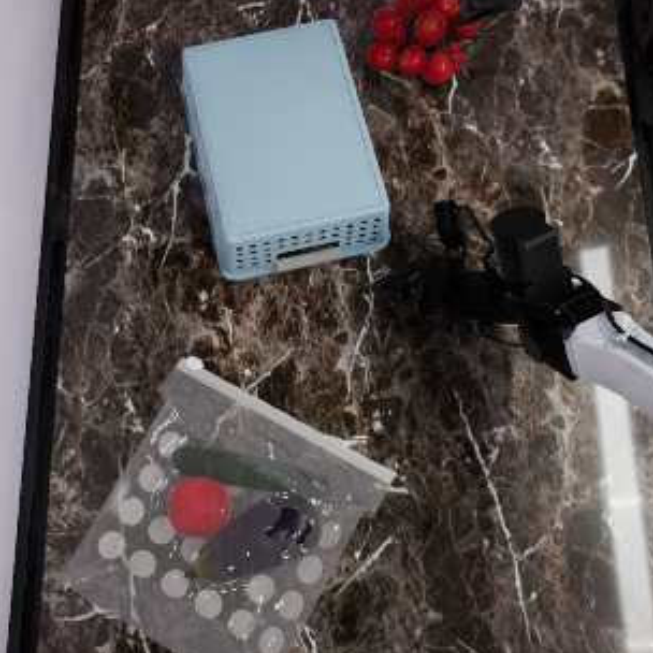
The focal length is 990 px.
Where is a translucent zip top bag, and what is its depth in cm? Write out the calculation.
Location: (187, 591)
Edges: (161, 644), (289, 415)
Size in pixels = √((289 - 161)² + (644 - 415)²) = 262 px
Actual size ≈ 27.6 cm
Depth = focal length × actual size / size in pixels = 990 × 27.6 / 262 = 104.3 cm
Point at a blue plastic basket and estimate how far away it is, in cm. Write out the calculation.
Location: (306, 166)
Edges: (260, 32), (310, 265)
Size in pixels = √((310 - 260)² + (265 - 32)²) = 238 px
Actual size ≈ 29.4 cm
Depth = focal length × actual size / size in pixels = 990 × 29.4 / 238 = 122.3 cm
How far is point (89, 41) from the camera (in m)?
1.33
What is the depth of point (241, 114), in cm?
118.2
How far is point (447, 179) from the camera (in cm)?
123.1
